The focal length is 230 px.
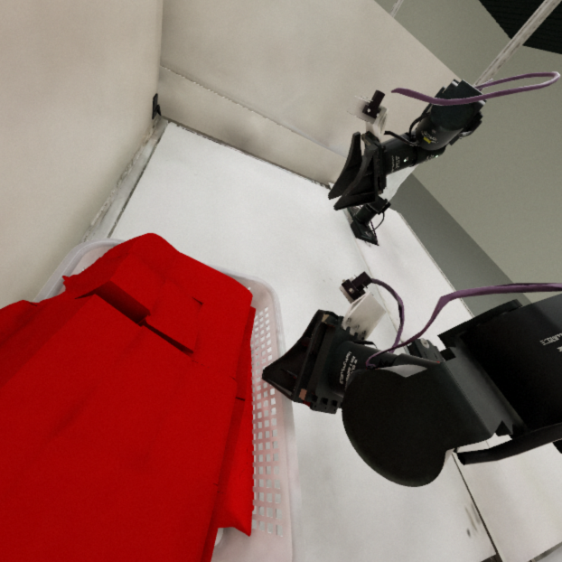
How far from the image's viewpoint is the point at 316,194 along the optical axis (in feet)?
3.16

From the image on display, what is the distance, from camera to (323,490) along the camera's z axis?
336 millimetres

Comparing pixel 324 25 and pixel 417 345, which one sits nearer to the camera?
pixel 417 345

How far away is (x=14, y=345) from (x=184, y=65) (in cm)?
95.9

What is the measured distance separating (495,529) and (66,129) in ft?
3.00

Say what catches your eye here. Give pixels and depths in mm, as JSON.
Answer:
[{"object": "white plastic basket", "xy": [265, 545], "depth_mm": 226}]

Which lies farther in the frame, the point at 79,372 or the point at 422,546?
the point at 422,546

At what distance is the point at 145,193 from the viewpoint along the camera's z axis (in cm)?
53.5

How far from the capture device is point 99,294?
0.19 meters

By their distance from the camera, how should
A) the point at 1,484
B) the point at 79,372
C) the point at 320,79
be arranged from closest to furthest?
the point at 1,484, the point at 79,372, the point at 320,79

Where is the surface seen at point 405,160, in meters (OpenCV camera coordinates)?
(0.216, -0.210, 0.406)

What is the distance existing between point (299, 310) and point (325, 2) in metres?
0.89

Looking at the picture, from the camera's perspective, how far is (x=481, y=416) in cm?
11.4

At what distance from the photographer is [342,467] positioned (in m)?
0.37

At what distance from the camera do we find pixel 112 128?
0.44m

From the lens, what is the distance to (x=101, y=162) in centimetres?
42.6

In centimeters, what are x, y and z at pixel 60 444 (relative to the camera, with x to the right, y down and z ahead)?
(-12.6, 9.4, 13.3)

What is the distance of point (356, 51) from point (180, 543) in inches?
45.44
